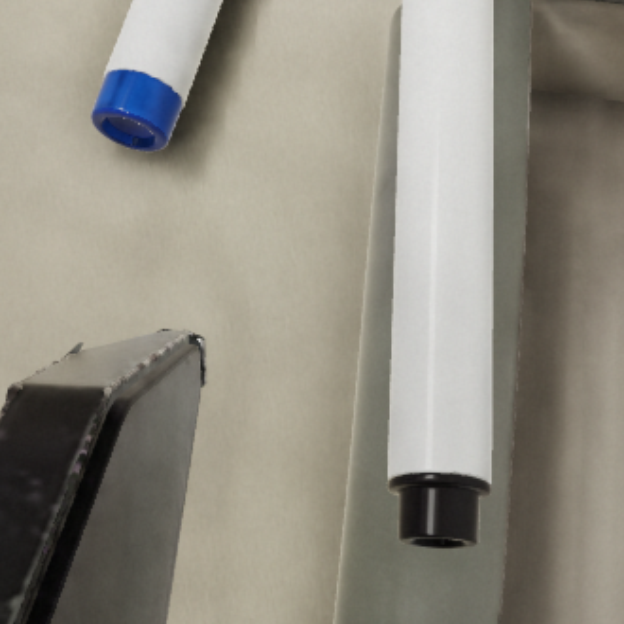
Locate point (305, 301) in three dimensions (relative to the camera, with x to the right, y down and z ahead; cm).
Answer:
(-0.1, -0.2, 20.7)

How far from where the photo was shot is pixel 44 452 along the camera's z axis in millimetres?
76

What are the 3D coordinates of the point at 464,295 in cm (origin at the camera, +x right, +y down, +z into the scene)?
(1.4, -0.1, 11.9)

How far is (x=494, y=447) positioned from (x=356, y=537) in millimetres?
21

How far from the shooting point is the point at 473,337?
4.65 inches

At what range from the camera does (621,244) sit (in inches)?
8.37

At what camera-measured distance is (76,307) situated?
202 millimetres

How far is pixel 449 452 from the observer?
114 mm

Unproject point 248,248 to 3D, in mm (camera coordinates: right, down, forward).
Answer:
(-10, -10, 208)

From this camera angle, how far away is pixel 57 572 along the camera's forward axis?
0.068 meters

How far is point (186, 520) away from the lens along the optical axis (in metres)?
0.194

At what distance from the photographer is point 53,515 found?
0.233 feet

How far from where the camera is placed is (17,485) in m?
0.073
